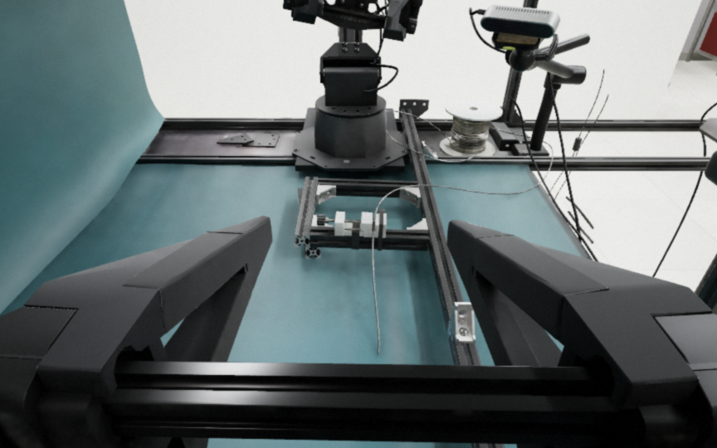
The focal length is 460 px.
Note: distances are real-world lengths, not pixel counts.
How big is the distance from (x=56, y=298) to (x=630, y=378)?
0.104 meters

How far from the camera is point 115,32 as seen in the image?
79.3 centimetres

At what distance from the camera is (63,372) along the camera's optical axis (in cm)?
7.5

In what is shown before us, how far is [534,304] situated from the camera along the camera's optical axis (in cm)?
10.3

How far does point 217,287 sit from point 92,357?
4.4 centimetres

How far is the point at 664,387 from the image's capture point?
0.075 metres

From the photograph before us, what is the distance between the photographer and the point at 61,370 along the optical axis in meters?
0.075

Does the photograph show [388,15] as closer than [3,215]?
Yes

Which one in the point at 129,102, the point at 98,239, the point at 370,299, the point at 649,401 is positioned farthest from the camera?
the point at 129,102

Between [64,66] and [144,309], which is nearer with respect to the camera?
[144,309]

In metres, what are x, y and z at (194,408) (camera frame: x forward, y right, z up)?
(0.081, -0.029, -0.033)

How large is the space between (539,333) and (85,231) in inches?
26.53

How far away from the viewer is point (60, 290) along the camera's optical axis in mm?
91

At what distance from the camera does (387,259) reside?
60.7 cm

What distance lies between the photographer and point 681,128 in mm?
979

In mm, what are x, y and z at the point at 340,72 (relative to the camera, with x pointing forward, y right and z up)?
(748, -30, 247)

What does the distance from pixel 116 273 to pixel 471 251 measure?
98 mm
